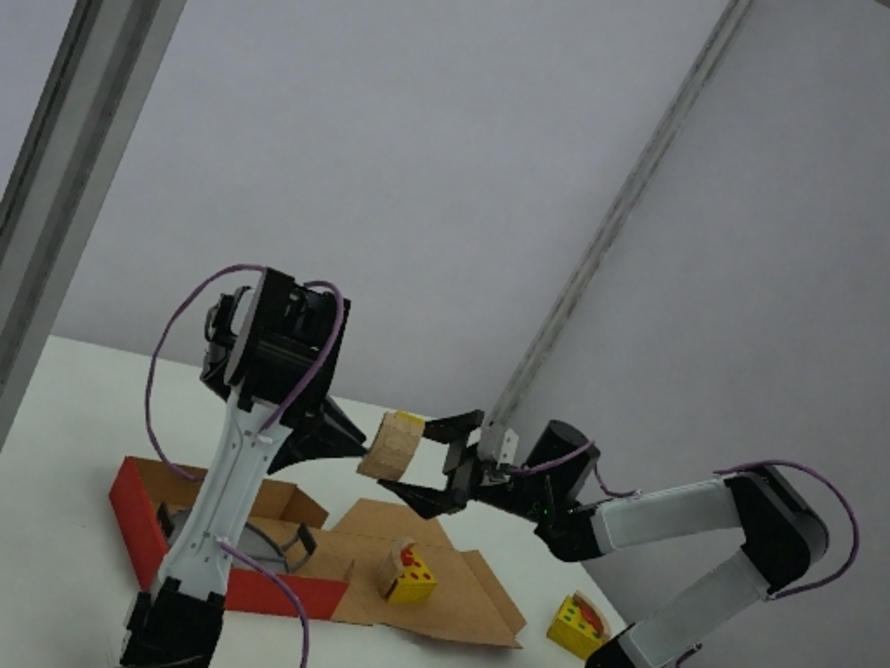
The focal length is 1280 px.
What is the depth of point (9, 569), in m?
1.39
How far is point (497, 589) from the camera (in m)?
1.80
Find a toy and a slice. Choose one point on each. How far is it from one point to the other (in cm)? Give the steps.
Toy: pixel (413, 587), depth ~ 166.6 cm
Slice: pixel (375, 464), depth ~ 155.9 cm
Offset across the image ~ 17.8 cm
Depth offset = 166.6 - 155.9 = 10.7 cm
Total distance = sqrt(offset across the image**2 + depth offset**2) = sqrt(17.8**2 + 10.7**2) = 20.8 cm
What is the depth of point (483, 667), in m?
1.63
